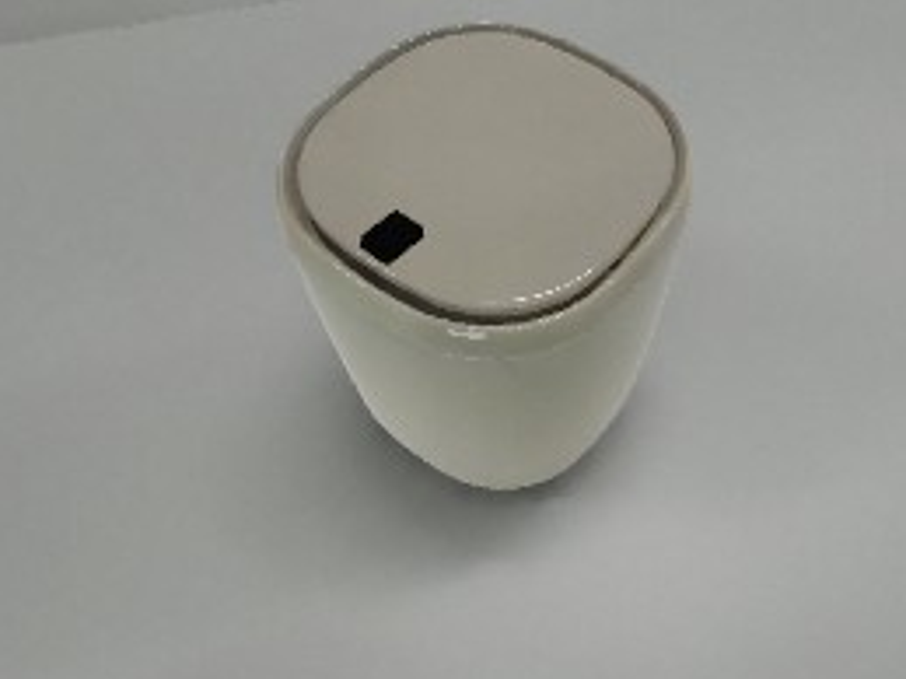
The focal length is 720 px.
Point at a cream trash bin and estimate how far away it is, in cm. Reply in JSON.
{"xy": [484, 260], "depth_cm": 22.1}
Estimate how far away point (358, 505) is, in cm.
33.7
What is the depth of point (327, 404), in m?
0.360
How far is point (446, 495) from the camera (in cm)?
33.9
